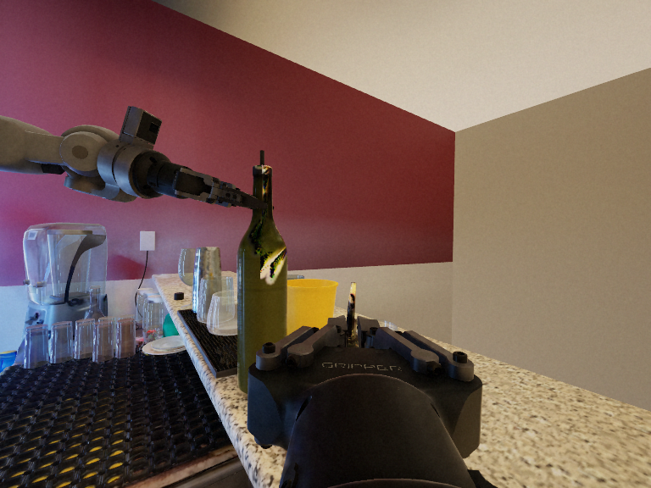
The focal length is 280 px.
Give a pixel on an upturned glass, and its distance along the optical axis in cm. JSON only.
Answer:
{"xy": [35, 352], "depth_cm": 98.1}

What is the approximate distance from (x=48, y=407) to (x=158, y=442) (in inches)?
15.62

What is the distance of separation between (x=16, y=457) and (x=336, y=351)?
896 mm

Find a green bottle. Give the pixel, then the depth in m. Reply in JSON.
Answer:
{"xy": [262, 244], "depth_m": 0.361}

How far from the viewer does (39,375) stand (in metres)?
0.925

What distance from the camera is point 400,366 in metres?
0.117

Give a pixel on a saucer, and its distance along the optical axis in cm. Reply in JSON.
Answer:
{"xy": [176, 341], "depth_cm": 122.7}

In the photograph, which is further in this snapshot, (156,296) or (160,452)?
(156,296)

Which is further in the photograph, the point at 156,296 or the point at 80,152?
the point at 156,296

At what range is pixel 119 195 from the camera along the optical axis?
1.366ft

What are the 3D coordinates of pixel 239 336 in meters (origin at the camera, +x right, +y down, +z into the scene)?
(-0.116, 0.125, 0.373)

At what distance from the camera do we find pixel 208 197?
0.369m

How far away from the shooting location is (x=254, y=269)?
35.8 centimetres

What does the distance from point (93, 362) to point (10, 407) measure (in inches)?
11.11

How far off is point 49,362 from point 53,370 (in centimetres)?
12.2

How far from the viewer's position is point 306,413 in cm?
7.9

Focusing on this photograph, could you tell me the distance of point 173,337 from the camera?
124.8 cm

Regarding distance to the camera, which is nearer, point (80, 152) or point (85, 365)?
point (80, 152)

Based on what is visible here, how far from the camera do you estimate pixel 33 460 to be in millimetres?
580

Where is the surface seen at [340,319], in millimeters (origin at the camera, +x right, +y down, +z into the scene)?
(10, 52, 188)
